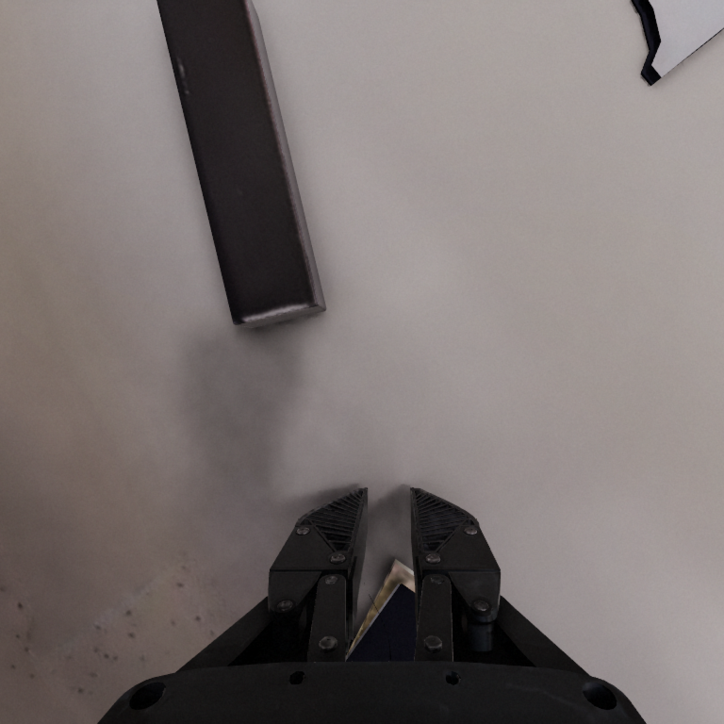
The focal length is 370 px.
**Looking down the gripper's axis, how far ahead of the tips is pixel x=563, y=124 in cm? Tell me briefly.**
1.4 centimetres in the pointing direction.

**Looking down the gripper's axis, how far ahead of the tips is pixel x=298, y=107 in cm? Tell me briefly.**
1.4 centimetres in the pointing direction.

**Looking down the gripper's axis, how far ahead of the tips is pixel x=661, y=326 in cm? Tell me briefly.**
1.4 centimetres in the pointing direction.

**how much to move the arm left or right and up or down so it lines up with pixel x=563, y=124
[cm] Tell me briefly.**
Move the gripper 9.0 centimetres to the right and 19.7 centimetres up.

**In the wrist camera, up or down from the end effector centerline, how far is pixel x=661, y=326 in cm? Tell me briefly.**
Go 9.2 centimetres up.

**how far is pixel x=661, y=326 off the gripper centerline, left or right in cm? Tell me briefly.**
Should be 14.2 centimetres to the right.

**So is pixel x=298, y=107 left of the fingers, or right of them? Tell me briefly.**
Hmm, left.

